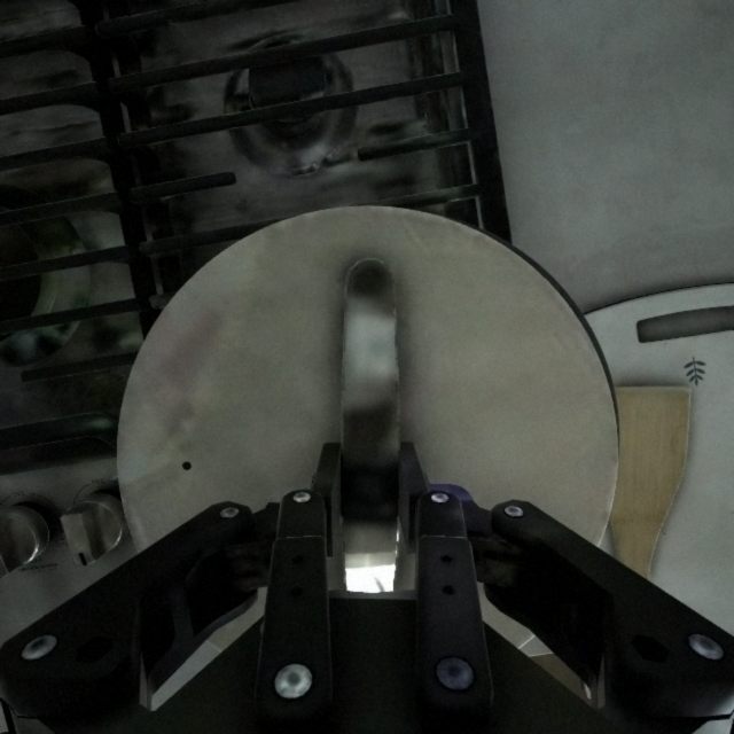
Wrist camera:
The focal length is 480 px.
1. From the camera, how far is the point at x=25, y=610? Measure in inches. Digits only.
14.8
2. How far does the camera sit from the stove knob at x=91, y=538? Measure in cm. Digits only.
32.8
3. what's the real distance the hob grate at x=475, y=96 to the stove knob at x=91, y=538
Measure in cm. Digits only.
38.6
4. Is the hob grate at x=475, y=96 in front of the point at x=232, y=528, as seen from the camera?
No
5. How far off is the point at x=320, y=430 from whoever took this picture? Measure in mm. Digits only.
191
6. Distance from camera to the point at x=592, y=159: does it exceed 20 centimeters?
Yes
